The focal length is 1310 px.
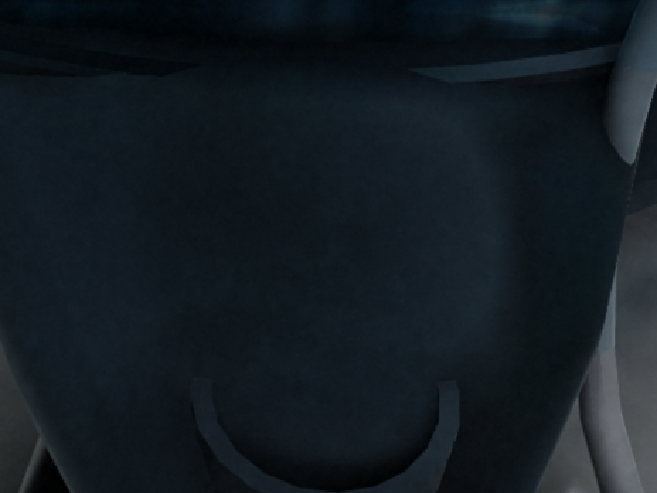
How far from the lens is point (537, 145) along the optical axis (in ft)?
0.610

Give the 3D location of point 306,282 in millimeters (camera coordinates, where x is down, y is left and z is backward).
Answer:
(5, 3, -163)

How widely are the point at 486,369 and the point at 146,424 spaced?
0.042m

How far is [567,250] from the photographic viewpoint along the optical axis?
17.5 cm

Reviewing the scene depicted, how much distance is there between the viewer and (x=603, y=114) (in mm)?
194

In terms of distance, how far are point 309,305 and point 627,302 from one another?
14.7 centimetres

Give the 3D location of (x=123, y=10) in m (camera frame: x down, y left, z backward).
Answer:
(-0.034, 0.030, -0.189)

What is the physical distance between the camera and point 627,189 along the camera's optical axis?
0.638ft

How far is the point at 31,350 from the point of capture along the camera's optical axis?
0.544ft

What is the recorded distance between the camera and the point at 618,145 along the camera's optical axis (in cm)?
19.5

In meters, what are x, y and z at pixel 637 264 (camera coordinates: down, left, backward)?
(0.004, -0.068, -0.300)

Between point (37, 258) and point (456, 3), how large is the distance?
0.071 meters

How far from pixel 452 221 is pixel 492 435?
2.9 cm

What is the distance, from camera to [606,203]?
0.614 ft

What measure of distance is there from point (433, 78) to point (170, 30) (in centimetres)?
3.9

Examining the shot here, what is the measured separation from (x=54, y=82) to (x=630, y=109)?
0.082 meters

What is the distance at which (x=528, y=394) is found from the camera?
0.539 feet

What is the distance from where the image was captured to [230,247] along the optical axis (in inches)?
6.48
